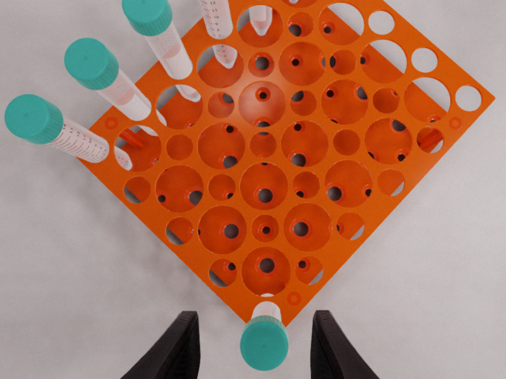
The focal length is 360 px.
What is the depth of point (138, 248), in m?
0.27
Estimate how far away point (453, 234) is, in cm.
27.2
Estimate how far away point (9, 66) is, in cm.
28.6
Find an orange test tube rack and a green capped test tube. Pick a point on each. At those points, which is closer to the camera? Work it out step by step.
Orange test tube rack: at (324, 138), depth ≈ 27.0 cm
Green capped test tube: at (73, 137), depth ≈ 18.2 cm
Depths: 18.2 < 27.0
Answer: green capped test tube
